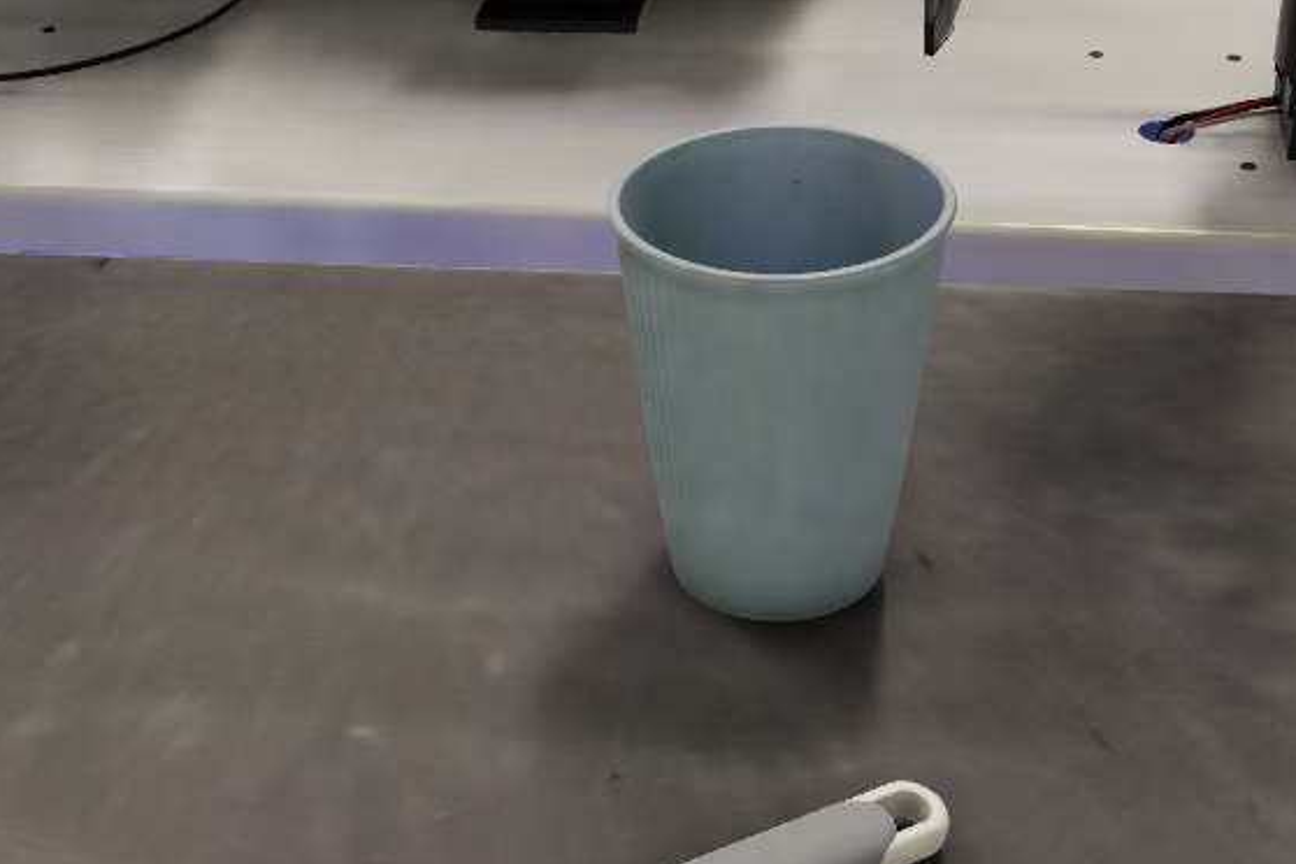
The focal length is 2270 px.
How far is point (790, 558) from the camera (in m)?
0.564
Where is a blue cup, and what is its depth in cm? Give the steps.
Position in the image: (756, 486)
Opposite edges: (702, 601), (798, 123)
Apparent size = sqrt((798 - 702)**2 + (601 - 123)**2) = 488 px
Real size ~ 12.4 cm
Distance from the camera = focal length * real size / apparent size = 2270 * 12.4 / 488 = 57.7 cm
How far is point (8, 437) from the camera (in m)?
0.680
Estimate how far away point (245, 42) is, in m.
0.914
